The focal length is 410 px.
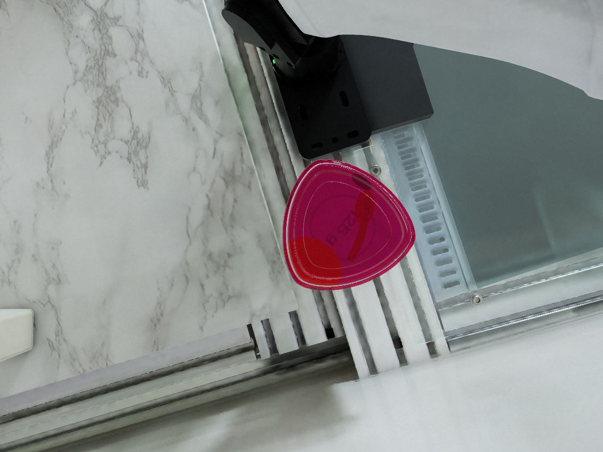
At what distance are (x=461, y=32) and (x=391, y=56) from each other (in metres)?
0.21

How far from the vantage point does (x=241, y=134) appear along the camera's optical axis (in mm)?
411

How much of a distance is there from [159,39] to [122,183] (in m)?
0.16

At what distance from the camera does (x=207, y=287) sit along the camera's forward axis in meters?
0.41

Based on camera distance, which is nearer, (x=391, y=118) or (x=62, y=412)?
(x=391, y=118)

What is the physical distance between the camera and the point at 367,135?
0.38 meters

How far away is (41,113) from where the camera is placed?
0.42 metres

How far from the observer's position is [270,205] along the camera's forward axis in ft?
1.40

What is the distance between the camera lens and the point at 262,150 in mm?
428

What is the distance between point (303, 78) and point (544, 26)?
24.0cm

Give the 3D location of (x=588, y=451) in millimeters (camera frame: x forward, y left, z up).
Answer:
(214, -144, -113)

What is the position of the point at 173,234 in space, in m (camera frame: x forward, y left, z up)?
(0.413, 0.131, -0.008)

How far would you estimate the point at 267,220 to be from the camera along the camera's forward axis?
16.07 inches

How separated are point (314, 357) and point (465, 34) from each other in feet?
1.17

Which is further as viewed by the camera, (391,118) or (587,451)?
(391,118)

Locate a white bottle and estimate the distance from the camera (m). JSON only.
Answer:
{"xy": [5, 329], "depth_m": 0.379}

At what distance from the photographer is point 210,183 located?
1.351ft

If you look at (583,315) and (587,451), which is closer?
(587,451)
